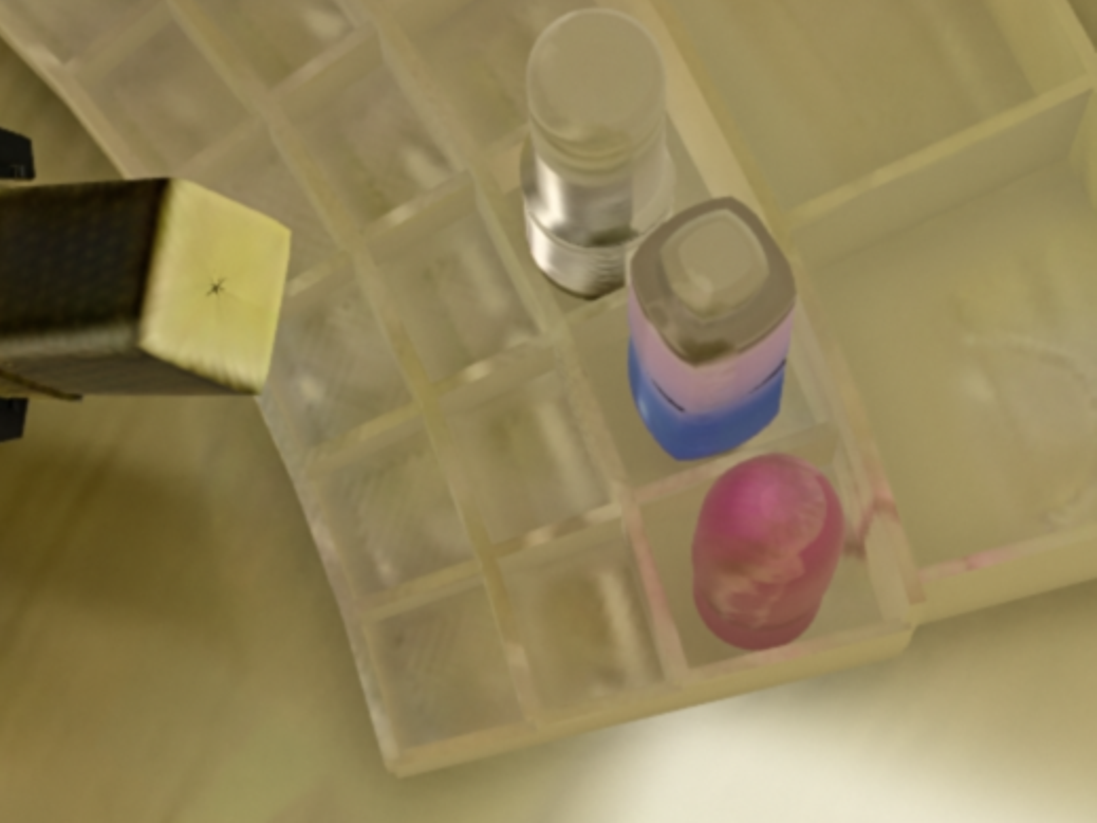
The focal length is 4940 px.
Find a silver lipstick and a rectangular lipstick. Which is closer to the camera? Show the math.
Silver lipstick: at (601, 64), depth ≈ 60.7 cm
Rectangular lipstick: at (106, 288), depth ≈ 55.0 cm
Compare the depths: 55.0 < 60.7
Answer: rectangular lipstick
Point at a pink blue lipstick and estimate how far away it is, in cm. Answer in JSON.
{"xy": [702, 297], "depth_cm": 60.5}
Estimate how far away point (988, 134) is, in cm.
65.4
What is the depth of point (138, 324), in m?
0.545
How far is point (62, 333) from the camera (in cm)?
55.4
